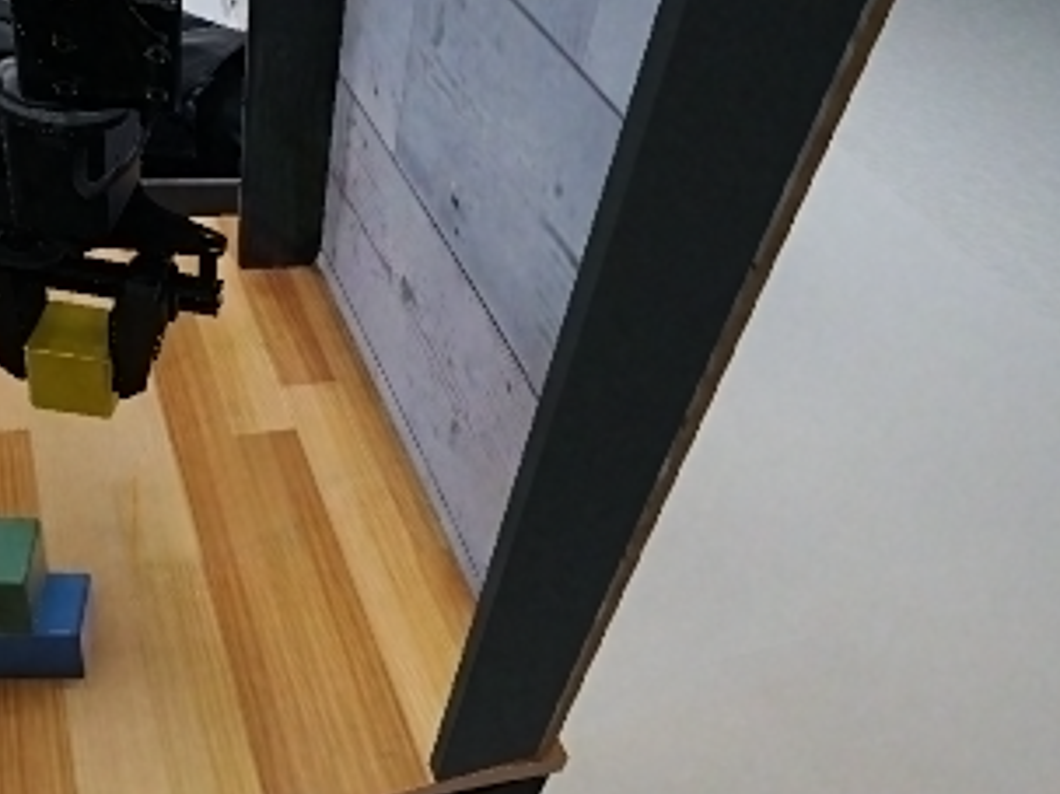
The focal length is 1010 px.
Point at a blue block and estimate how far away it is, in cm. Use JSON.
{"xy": [29, 652], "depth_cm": 37.0}
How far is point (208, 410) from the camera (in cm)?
50.5
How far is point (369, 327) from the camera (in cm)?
54.0
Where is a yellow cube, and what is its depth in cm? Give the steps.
Pixel: (68, 358)
Edges: (71, 301), (71, 412)
Span in pixels = 412 − 301 = 111 px
Physical span ≈ 4.1 cm
Depth = focal length × physical span ÷ span in pixels = 1010 × 4.1 ÷ 111 = 37.3 cm
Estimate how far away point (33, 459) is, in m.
0.460
